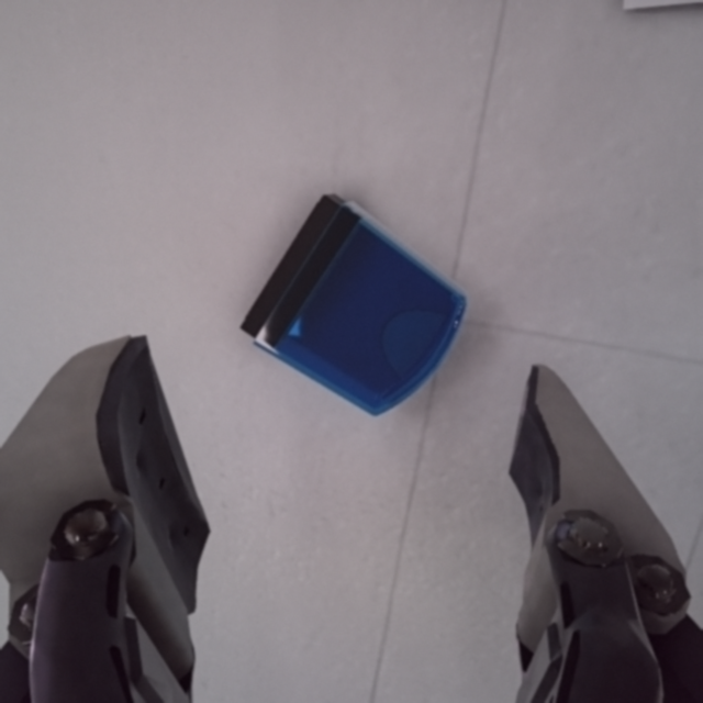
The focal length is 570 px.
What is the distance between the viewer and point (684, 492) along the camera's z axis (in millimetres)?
180

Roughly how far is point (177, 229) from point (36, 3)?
0.256 feet

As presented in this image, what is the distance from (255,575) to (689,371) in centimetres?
16.5

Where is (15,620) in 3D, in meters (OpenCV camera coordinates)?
(-0.047, 0.038, 0.079)

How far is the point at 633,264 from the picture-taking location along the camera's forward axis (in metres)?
0.17

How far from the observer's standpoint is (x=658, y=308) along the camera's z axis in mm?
167

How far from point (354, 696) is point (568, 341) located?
0.527 ft

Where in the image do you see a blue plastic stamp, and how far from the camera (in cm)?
(341, 310), 16.1 cm

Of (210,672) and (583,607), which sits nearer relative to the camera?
(583,607)

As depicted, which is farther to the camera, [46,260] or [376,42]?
[46,260]

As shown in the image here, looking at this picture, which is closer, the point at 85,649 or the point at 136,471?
the point at 85,649

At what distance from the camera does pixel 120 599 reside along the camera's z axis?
70 mm

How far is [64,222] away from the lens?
190mm

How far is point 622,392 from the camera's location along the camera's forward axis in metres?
0.17

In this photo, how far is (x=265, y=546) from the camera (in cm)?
21.0

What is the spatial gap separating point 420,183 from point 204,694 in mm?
218

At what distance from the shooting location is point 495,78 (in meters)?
0.16

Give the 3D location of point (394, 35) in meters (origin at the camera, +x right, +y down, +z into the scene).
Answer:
(0.012, -0.089, 0.159)
